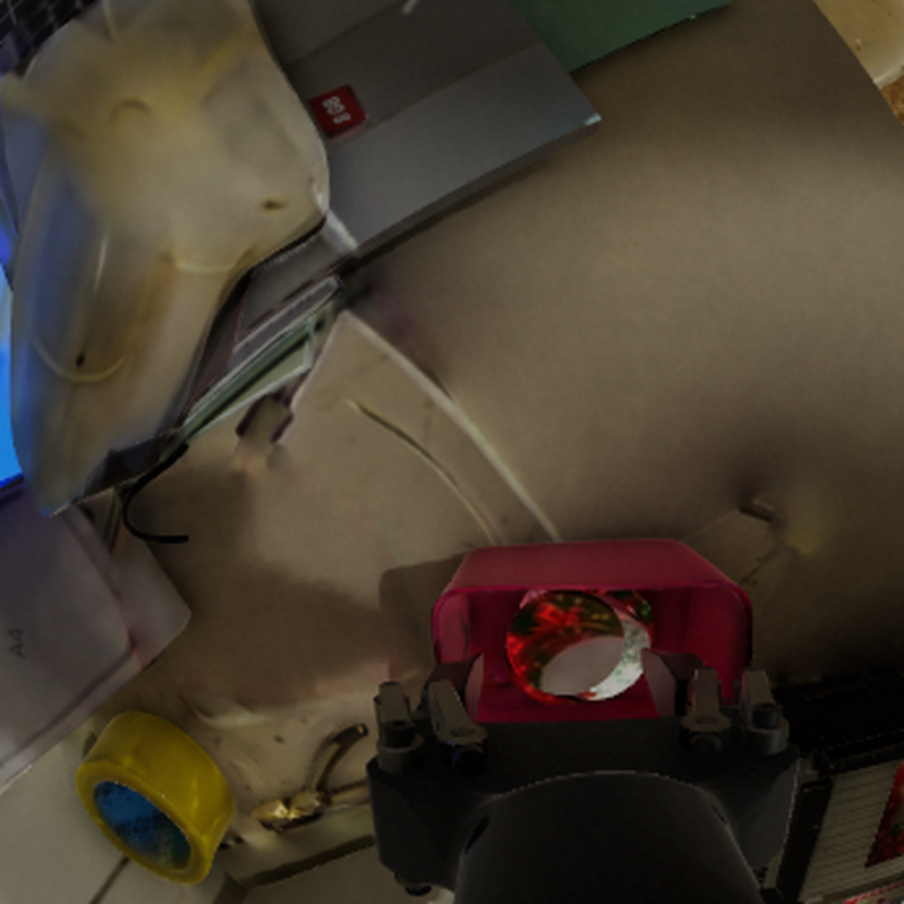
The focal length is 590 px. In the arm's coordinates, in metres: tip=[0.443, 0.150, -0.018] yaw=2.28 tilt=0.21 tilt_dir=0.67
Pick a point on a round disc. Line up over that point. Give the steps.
Round disc: at (555, 633)
Going straight down, the gripper lands at: (559, 627)
Error right in the picture ≈ -0.001 m
Error up in the picture ≈ -0.003 m
Picture right, in the arm's axes = (cos(yaw), sin(yaw)) = (cos(2.28), sin(2.28)) = (-0.651, 0.759)
Picture up, in the arm's axes = (-sin(yaw), cos(yaw)) = (-0.759, -0.651)
Move = error right × picture right + error up × picture up = -0.001 × (-0.651, 0.759) + (-0.003) × (-0.759, -0.651) = (0.003, 0.001) m
Goal = tip + move = (0.443, 0.150) + (0.003, 0.001) = (0.446, 0.151) m
Distance to move = √(0.003² + 0.001²) = 0.003 m
Lined up before the move (within 0.02 m)? 0.003 < 0.02, so yes
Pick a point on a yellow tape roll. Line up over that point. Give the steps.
Yellow tape roll: at (160, 777)
Going straight down, the gripper lands at: (559, 627)
Error right in the picture ≈ -0.231 m
Error up in the picture ≈ -0.100 m
Picture right, in the arm's axes = (cos(yaw), sin(yaw)) = (cos(2.28), sin(2.28)) = (-0.651, 0.759)
Picture up, in the arm's axes = (-sin(yaw), cos(yaw)) = (-0.759, -0.651)
Move = error right × picture right + error up × picture up = -0.231 × (-0.651, 0.759) + (-0.100) × (-0.759, -0.651) = (0.226, -0.110) m
Goal = tip + move = (0.443, 0.150) + (0.226, -0.110) = (0.669, 0.040) m
Distance to move = √(0.226² + (-0.110)²) = 0.251 m
Lined up before the move (within 0.02 m)? 0.251 ≥ 0.02, so no
